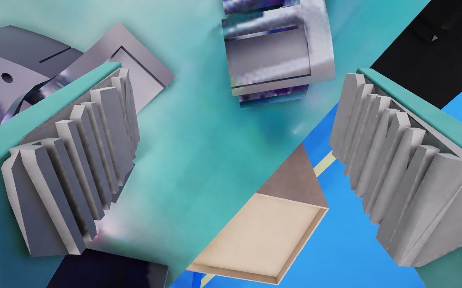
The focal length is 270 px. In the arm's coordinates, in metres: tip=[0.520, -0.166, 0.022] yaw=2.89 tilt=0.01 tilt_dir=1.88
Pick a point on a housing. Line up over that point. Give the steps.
Housing: pixel (297, 51)
Spot straight below the gripper: (236, 71)
Error right in the image ≈ 0.023 m
Error up in the image ≈ 0.008 m
Image right, in the arm's axes = (cos(yaw), sin(yaw)) = (cos(2.89), sin(2.89)) = (-0.969, 0.249)
Image up, in the arm's axes = (-sin(yaw), cos(yaw)) = (-0.249, -0.969)
Move = error right × image right + error up × image up = 0.023 × (-0.969, 0.249) + 0.008 × (-0.249, -0.969) = (-0.024, -0.002) m
New position = tip + move = (0.520, -0.166) + (-0.024, -0.002) = (0.496, -0.168) m
Length of the move = √((-0.024)² + (-0.002)²) = 0.024 m
Lined up to begin with (within 0.02 m)? 0.024 ≥ 0.02, so no
